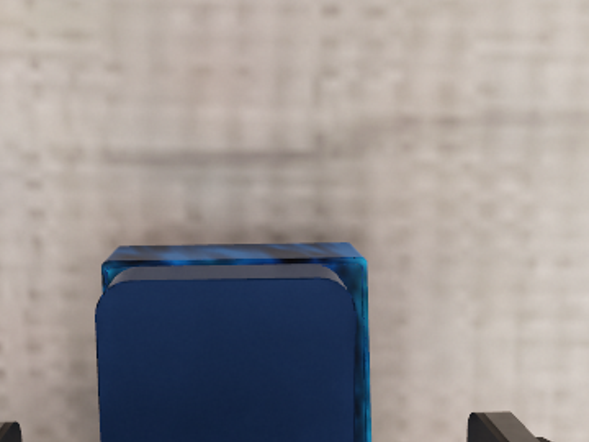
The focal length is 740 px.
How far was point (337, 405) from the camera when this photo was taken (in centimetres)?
16.9

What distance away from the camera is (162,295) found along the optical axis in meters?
0.16

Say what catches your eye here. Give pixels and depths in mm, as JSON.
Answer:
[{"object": "blue box", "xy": [239, 414], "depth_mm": 168}]

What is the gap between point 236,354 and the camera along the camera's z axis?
0.17 m

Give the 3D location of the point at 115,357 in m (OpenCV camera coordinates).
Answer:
(-0.040, 0.031, 0.164)

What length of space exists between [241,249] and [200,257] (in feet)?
0.05

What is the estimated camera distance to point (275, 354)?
167 mm

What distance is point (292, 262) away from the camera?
18.1 cm

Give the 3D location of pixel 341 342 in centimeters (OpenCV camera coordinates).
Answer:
(1.0, 2.8, 16.8)

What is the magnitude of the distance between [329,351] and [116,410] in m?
0.05

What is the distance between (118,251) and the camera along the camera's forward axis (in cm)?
19.2

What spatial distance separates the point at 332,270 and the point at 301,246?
0.02 meters

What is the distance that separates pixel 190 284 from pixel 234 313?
0.01 metres

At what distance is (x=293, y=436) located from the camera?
0.17 meters

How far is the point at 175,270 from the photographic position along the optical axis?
17.3 centimetres
